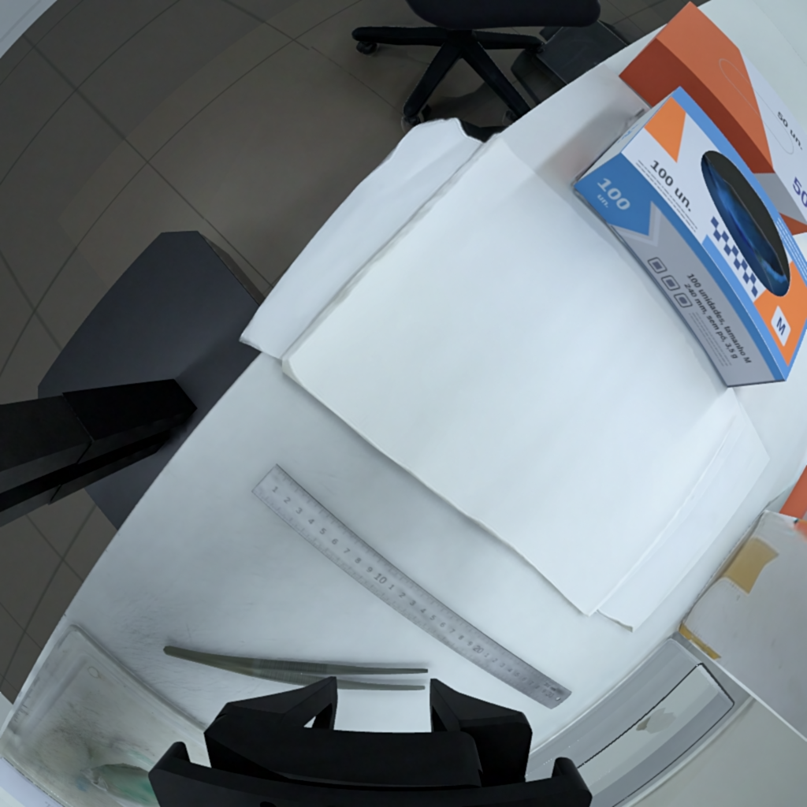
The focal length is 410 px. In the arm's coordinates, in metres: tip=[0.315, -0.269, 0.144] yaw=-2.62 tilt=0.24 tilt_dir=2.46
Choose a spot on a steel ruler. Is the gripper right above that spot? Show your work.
Steel ruler: pixel (281, 498)
Going straight down, the gripper lands at: (376, 580)
Error right in the picture ≈ -0.058 m
Error up in the picture ≈ 0.058 m
Picture right, in the arm's axes = (cos(yaw), sin(yaw)) = (cos(-2.62), sin(-2.62)) = (-0.867, -0.498)
Picture up, in the arm's axes = (-sin(yaw), cos(yaw)) = (0.498, -0.867)
Move = error right × picture right + error up × picture up = -0.058 × (-0.867, -0.498) + 0.058 × (0.498, -0.867) = (0.079, -0.021) m
Target = tip + move = (0.315, -0.269) + (0.079, -0.021) = (0.394, -0.290) m
Length of the move = √(0.079² + (-0.021)²) = 0.082 m
Lined up (within 0.02 m)? 0.082 ≥ 0.02, so no
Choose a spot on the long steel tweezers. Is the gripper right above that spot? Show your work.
Long steel tweezers: pixel (287, 671)
Going straight down, the gripper lands at: (376, 580)
Error right in the picture ≈ -0.066 m
Error up in the picture ≈ -0.075 m
Picture right, in the arm's axes = (cos(yaw), sin(yaw)) = (cos(-2.62), sin(-2.62)) = (-0.867, -0.498)
Picture up, in the arm's axes = (-sin(yaw), cos(yaw)) = (0.498, -0.867)
Move = error right × picture right + error up × picture up = -0.066 × (-0.867, -0.498) + (-0.075) × (0.498, -0.867) = (0.020, 0.098) m
Target = tip + move = (0.315, -0.269) + (0.020, 0.098) = (0.335, -0.171) m
Length of the move = √(0.020² + 0.098²) = 0.100 m
Lined up (within 0.02 m)? 0.100 ≥ 0.02, so no
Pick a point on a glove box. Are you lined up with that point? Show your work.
Glove box: pixel (724, 309)
Going straight down, the gripper lands at: (376, 580)
Error right in the picture ≈ 0.227 m
Error up in the picture ≈ 0.182 m
Picture right, in the arm's axes = (cos(yaw), sin(yaw)) = (cos(-2.62), sin(-2.62)) = (-0.867, -0.498)
Picture up, in the arm's axes = (-sin(yaw), cos(yaw)) = (0.498, -0.867)
Move = error right × picture right + error up × picture up = 0.227 × (-0.867, -0.498) + 0.182 × (0.498, -0.867) = (-0.106, -0.271) m
Target = tip + move = (0.315, -0.269) + (-0.106, -0.271) = (0.209, -0.540) m
Length of the move = √((-0.106)² + (-0.271)²) = 0.291 m
Lined up (within 0.02 m)? 0.291 ≥ 0.02, so no
